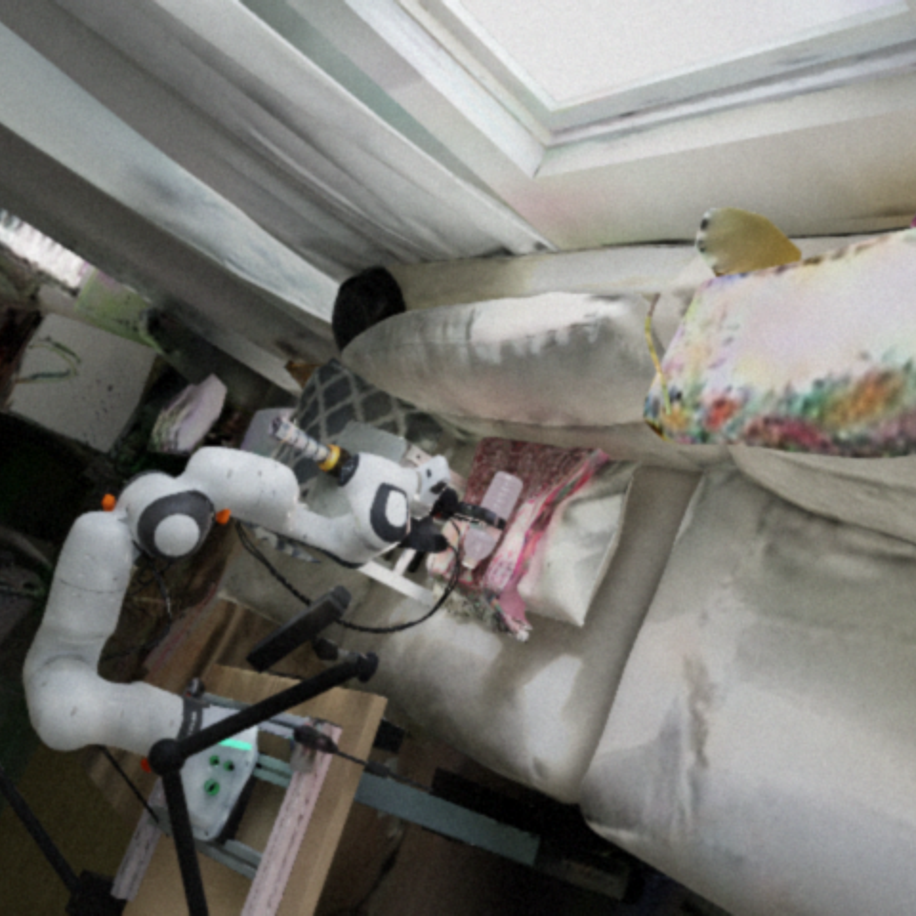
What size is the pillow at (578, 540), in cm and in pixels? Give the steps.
Physical size ≈ 32.9 cm
Edges: (545, 616), (615, 458)
Size in the image = √((615 - 545)² + (616 - 458)²) = 173 px
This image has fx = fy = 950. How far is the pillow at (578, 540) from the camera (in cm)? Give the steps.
Distance = focal length × physical size / size in the image = 950 × 32.9 / 173 = 180.7 cm
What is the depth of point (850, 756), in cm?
129.7
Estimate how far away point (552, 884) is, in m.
2.125
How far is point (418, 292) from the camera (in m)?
2.283
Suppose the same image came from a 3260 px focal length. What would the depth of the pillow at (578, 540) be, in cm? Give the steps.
Distance = focal length × physical size / size in the image = 3260 × 32.9 / 173 = 620.0 cm
